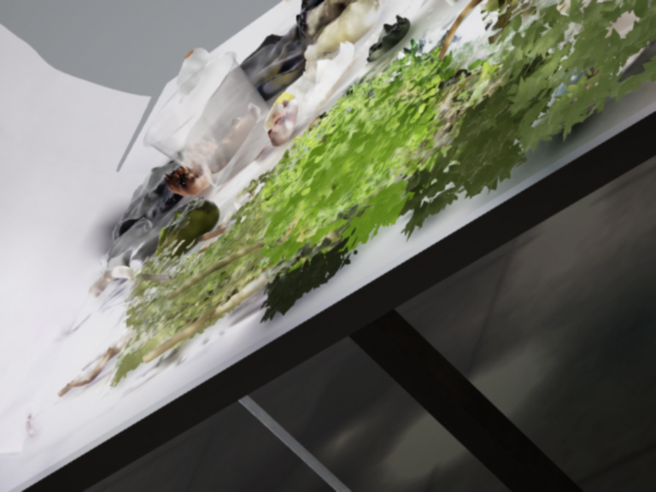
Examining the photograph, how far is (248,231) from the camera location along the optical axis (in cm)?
214.1

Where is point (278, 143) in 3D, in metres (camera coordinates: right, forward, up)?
(-0.044, 2.315, 0.091)

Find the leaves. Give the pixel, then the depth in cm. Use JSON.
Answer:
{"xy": [594, 19], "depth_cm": 182.6}

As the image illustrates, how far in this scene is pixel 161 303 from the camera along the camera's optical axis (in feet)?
7.213

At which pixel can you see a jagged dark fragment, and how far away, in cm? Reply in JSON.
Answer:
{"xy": [392, 36], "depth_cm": 226.7}

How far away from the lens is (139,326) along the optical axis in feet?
7.175

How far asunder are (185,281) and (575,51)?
0.490 meters

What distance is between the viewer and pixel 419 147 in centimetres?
196.3

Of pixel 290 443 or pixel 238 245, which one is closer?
pixel 238 245

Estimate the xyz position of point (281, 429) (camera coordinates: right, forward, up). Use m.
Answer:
(-0.054, 3.014, -0.211)

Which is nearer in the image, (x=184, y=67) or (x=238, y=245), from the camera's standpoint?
(x=238, y=245)

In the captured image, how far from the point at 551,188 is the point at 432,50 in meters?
0.275

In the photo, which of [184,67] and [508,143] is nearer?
[508,143]

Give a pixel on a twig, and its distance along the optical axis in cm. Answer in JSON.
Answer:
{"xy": [258, 284], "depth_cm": 207.4}

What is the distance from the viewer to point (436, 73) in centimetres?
202.3

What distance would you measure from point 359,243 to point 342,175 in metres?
0.071

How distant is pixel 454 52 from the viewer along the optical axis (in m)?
2.132

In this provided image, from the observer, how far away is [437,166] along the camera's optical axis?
1900 mm

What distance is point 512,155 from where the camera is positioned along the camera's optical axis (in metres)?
1.842

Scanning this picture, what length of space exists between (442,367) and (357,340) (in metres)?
0.098
